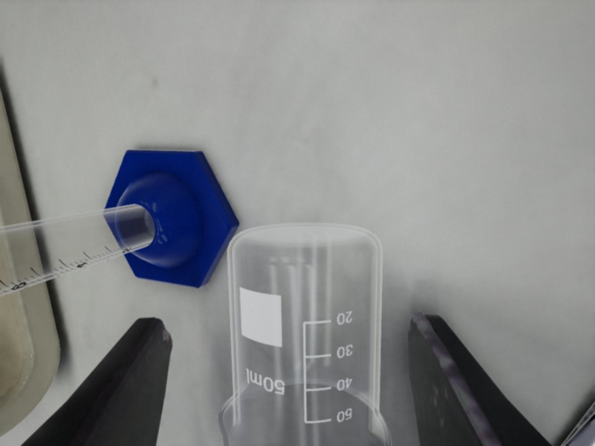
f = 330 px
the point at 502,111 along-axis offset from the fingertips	0.03 m
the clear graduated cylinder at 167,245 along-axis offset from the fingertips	0.03 m
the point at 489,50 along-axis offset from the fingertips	0.03 m
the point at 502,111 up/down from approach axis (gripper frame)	0.06 m up
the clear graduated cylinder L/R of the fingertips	left
